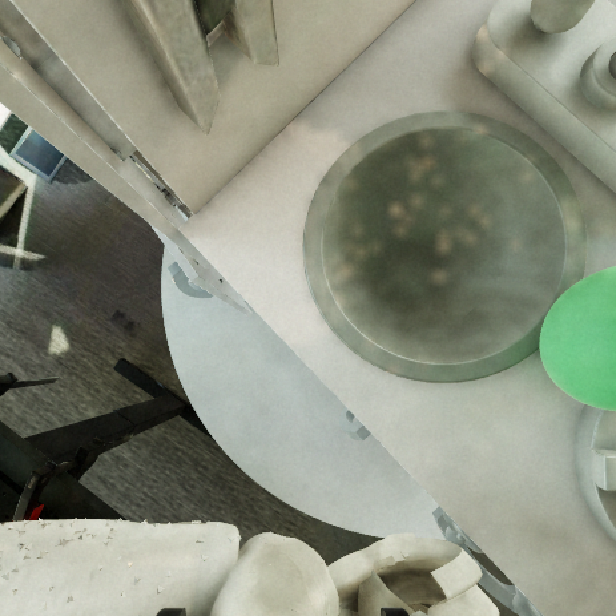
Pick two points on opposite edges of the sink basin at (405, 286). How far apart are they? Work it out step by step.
Real span ≈ 16.6 cm
Edges: (369, 363), (514, 127)
Span in the image = √((514 - 369)² + (363 - 127)²) = 277 px
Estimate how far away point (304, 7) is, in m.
0.150
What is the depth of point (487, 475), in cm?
19.4
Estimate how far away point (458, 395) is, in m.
0.197
